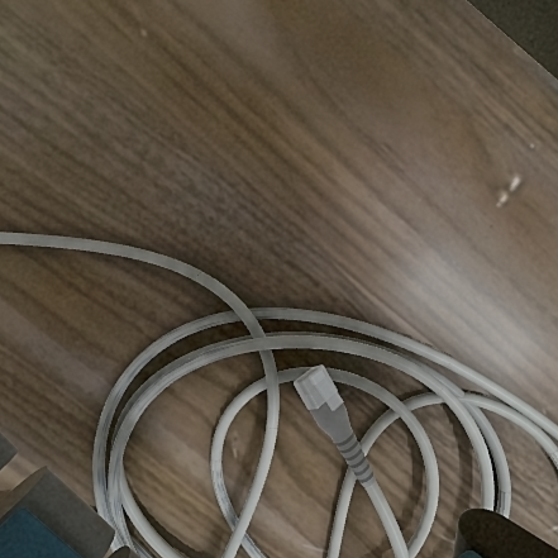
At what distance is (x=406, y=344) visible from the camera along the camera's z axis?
0.145 metres

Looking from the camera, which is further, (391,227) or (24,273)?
(24,273)

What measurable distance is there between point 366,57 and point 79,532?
0.570 feet

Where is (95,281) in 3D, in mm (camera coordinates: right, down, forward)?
(-79, 1, 164)

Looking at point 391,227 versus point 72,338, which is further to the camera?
point 72,338

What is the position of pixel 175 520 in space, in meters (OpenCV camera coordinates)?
(-0.048, 0.113, 0.174)

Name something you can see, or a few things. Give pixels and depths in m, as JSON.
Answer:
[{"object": "white cable", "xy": [118, 248], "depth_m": 0.153}]

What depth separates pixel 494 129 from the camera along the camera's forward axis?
0.137 metres

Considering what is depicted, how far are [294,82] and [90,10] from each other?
0.086 meters

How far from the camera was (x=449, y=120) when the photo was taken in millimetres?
139

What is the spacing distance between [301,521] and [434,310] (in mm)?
114

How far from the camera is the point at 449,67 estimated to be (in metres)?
0.136

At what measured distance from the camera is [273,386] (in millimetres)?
147

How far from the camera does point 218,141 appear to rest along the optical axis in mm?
150

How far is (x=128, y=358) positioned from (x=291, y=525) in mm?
107

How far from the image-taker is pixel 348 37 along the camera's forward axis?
13.9 centimetres

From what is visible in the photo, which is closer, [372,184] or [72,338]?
[372,184]

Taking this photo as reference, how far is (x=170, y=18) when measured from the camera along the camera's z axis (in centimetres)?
14.6
